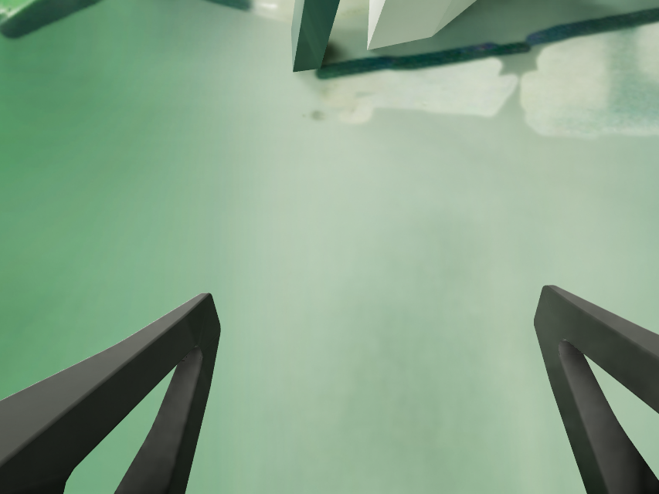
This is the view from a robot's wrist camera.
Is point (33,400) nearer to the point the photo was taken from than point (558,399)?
Yep

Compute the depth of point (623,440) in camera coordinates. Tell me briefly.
Somewhere near 9.0cm.

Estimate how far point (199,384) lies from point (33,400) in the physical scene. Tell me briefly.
It's about 4.5cm.

